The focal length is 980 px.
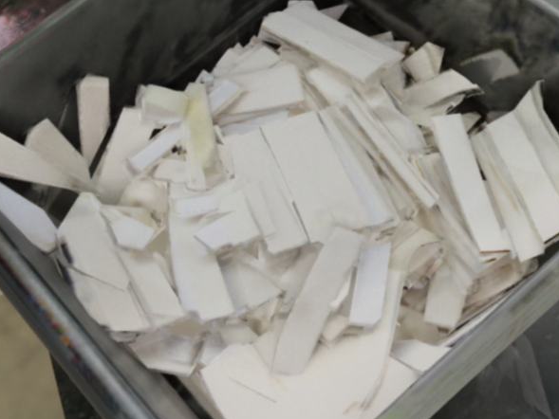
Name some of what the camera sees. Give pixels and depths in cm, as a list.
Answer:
- white offcut (315, 290): 63.5 cm

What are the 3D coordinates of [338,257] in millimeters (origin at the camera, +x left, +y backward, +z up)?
(-38, -639, -31)

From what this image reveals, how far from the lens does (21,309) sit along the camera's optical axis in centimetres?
57.5

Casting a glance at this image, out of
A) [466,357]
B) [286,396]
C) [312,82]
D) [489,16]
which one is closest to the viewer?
[466,357]

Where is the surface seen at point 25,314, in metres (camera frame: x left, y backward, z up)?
(0.149, -0.573, -0.061)

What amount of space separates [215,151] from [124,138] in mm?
70

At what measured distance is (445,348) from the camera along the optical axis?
595mm

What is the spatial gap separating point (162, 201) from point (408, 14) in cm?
22.9

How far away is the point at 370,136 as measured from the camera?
68.4 cm

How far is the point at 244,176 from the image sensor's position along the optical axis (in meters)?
0.676

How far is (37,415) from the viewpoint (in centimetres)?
190.5

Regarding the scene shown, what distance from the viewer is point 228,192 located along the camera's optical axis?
26.43 inches

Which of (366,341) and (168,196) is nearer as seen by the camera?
(366,341)

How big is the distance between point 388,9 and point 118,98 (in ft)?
0.705

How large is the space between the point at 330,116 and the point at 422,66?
0.270 ft

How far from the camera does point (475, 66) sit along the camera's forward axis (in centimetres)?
70.0

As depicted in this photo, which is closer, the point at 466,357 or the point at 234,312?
the point at 466,357

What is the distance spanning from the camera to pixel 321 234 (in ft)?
2.118
